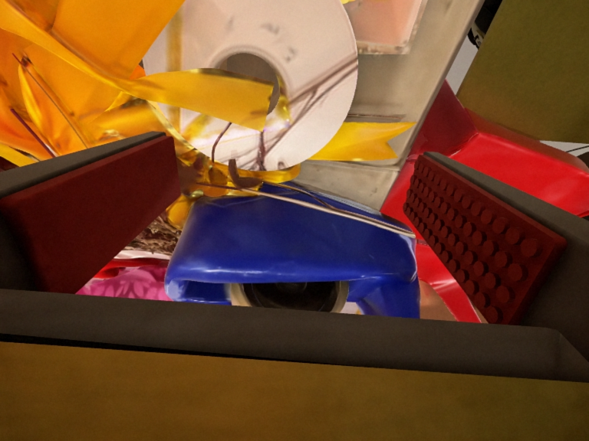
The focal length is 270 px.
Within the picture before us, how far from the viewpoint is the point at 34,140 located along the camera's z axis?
16.7cm

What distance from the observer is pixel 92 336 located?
0.82 inches

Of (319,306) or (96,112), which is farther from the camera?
(319,306)

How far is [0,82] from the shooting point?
0.148 metres

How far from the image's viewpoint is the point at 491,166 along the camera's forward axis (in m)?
0.430

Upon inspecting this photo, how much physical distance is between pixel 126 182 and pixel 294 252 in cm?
13.9

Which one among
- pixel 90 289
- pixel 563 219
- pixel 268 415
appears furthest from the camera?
pixel 90 289

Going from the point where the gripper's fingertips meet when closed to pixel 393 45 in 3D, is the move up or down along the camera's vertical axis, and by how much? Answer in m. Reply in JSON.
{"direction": "up", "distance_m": 0.074}

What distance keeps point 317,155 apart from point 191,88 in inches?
3.49

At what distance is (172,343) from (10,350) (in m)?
0.010

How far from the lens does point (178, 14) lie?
0.122 meters

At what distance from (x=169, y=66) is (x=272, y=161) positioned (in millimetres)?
75

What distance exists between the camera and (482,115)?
49.2 centimetres

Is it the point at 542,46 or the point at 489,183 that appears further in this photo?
the point at 542,46

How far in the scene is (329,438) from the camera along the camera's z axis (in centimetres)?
1.5

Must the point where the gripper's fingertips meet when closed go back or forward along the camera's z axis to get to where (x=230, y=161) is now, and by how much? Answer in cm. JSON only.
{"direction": "forward", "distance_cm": 5.6}

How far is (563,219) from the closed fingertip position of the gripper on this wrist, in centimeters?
7.8

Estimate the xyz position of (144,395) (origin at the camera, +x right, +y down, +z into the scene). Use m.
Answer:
(-0.009, 0.011, 0.017)

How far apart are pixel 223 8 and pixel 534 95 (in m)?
0.567

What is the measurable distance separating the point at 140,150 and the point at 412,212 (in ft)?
0.274

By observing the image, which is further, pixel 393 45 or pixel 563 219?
pixel 393 45

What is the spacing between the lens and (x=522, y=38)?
0.401 meters

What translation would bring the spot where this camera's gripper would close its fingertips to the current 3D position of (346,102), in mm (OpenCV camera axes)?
(28, -41, 38)

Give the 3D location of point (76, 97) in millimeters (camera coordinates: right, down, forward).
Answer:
(-122, -69, 152)

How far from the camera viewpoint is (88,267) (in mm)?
57

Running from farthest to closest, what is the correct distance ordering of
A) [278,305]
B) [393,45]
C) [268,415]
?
[278,305] → [393,45] → [268,415]

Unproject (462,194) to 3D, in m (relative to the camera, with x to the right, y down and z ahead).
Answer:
(0.040, -0.006, 0.065)
